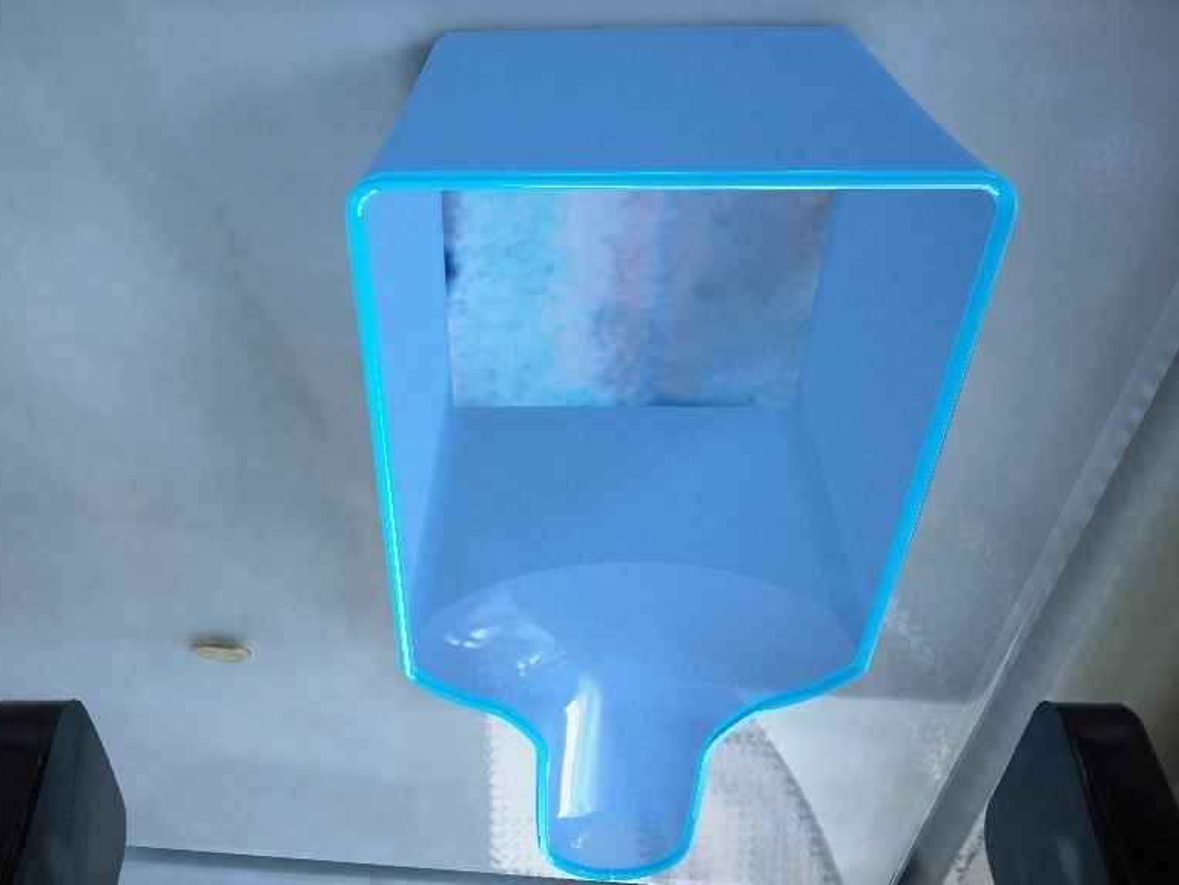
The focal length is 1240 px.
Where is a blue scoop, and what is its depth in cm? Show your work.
Position in the image: (502, 288)
Edges: (517, 728), (738, 26)
Size in the image = √((738 - 517)² + (728 - 26)²) = 736 px
Real size ≈ 9.2 cm
Depth = focal length · real size / size in the image = 1240 · 9.2 / 736 = 15.5 cm
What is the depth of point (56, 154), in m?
0.157
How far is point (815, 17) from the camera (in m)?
0.141
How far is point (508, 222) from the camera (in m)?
0.156
